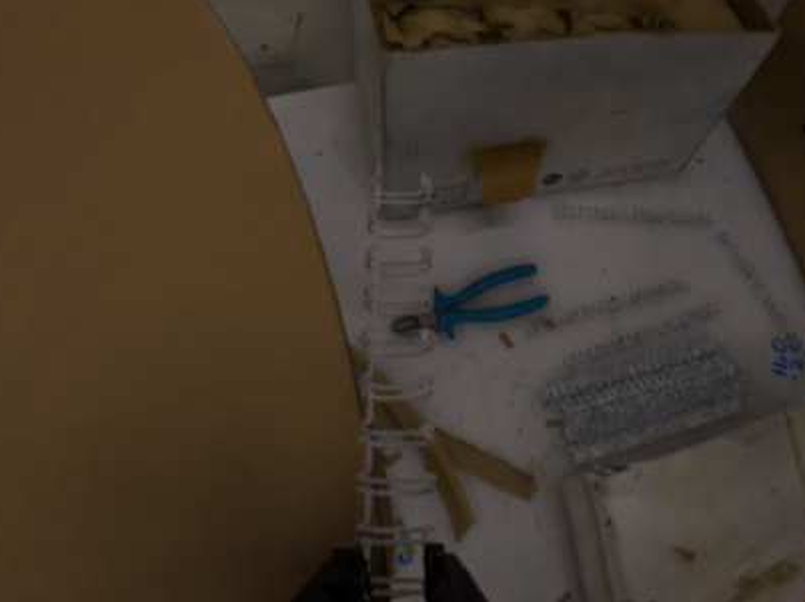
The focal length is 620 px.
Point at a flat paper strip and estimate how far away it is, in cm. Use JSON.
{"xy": [463, 455], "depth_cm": 51.2}
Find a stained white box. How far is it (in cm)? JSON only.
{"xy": [691, 587], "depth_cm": 37.6}
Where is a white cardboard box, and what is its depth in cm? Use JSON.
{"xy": [577, 75], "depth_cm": 42.0}
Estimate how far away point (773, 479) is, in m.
0.409
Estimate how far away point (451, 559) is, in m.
0.081
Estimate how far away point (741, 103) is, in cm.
61.3
